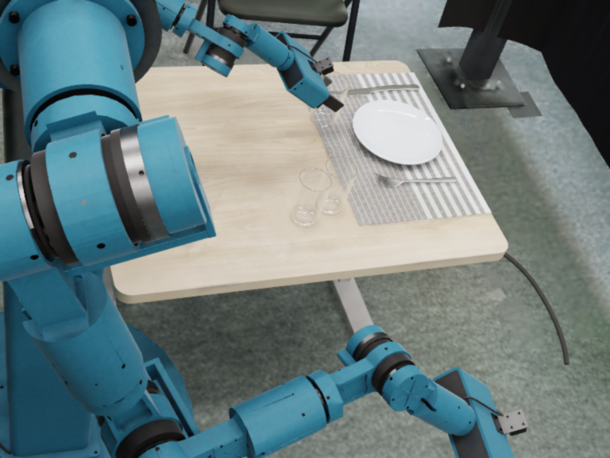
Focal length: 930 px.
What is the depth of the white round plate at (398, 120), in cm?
201.8
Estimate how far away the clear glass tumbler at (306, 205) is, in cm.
181.5
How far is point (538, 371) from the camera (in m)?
2.46
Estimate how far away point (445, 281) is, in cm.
260.3
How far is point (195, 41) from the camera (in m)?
3.08
